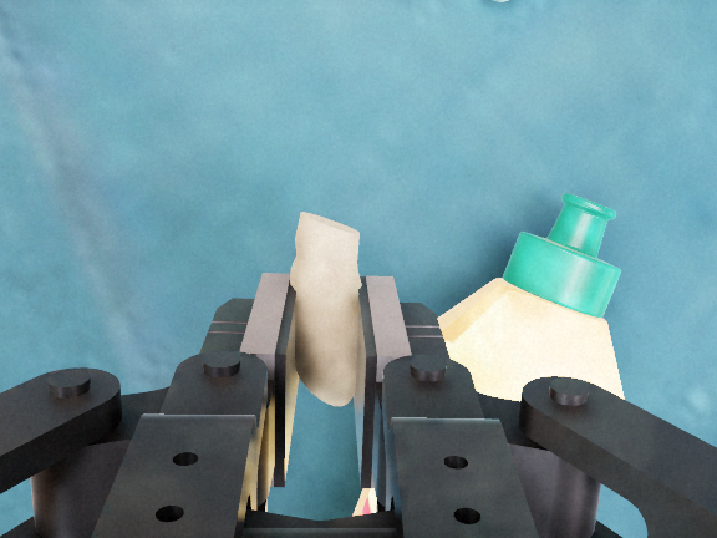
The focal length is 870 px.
What's the z-distance of the point at x=162, y=340 from the camera? Round it.
Close to 0.26 m.

Is the point at x=396, y=495 further back in the scene than the point at x=103, y=311?
No.

Give the depth of the point at x=341, y=308 relative to the camera. Round it.
0.15 m.

What's the depth of the point at x=61, y=252 in this frame? Round it.
0.26 m.

Would you say the point at x=412, y=257 or the point at x=71, y=506 is farther from the camera?
The point at x=412, y=257.

If you stretched a string from the point at x=71, y=506 straight to the point at x=61, y=252, how long would it be? Round it.
They're about 0.16 m apart.

How far is it from the point at x=162, y=340 over to the point at x=341, y=308? Round it.
I'd say 0.13 m.

